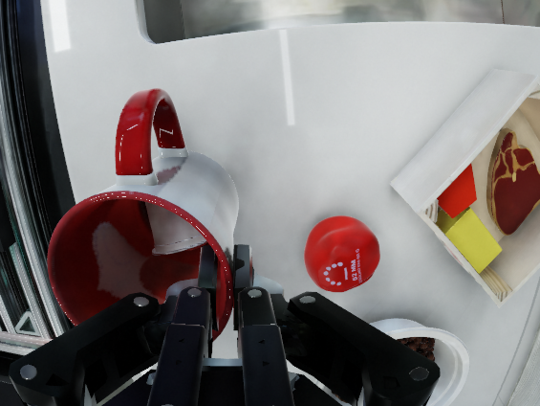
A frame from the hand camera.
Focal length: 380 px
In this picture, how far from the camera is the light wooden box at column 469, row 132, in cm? About 24.5 cm.
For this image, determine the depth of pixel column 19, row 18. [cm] About 27.7 cm.
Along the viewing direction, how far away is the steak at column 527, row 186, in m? About 0.287 m.
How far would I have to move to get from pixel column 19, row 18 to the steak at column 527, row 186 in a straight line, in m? About 0.494 m.
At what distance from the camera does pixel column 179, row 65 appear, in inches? About 10.4 in.
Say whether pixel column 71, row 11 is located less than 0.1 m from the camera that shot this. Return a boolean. False
